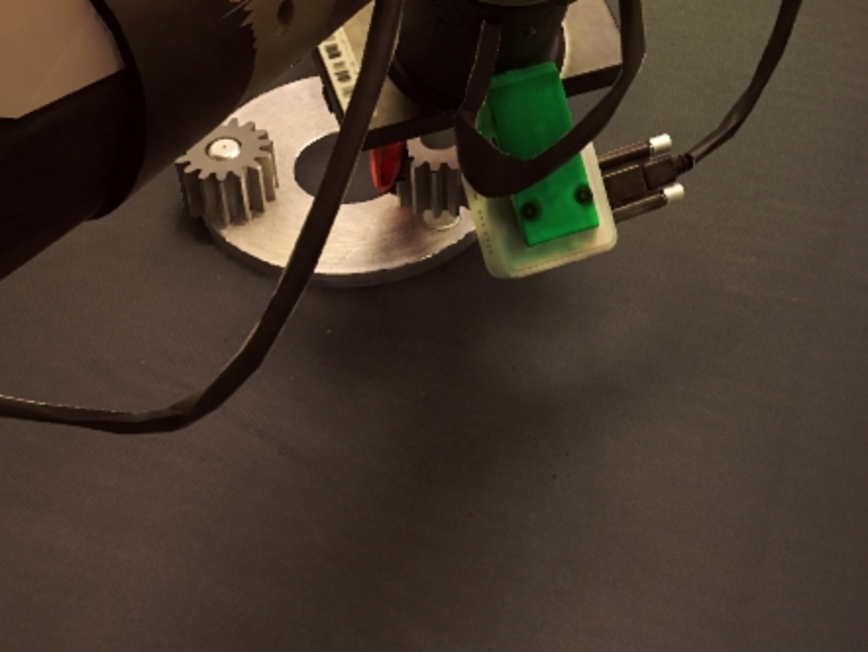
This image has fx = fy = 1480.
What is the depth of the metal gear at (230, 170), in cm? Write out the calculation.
Physical span ~ 4.2 cm
Endpoints: (178, 181), (274, 162)
Span in pixels = sqrt((274 - 178)**2 + (181 - 162)**2) = 98 px
Distance from the camera = focal length * physical span / span in pixels = 1480 * 4.2 / 98 = 63.4 cm
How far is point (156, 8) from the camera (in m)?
0.25
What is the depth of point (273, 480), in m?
0.54
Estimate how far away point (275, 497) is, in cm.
53.7
